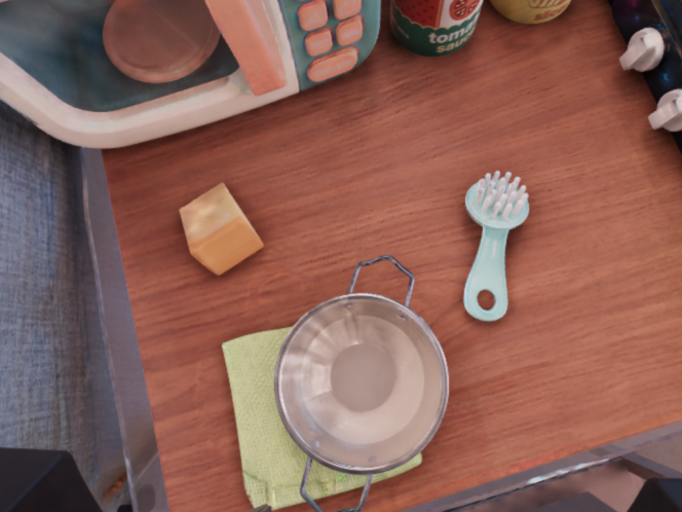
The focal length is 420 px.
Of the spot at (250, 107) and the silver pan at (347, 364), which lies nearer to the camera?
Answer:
the silver pan at (347, 364)
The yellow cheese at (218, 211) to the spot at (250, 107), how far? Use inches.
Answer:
3.4in
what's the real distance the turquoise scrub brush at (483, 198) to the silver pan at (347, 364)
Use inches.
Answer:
5.5in
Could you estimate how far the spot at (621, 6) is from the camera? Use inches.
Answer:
11.7in
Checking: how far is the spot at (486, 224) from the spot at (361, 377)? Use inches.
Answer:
5.0in
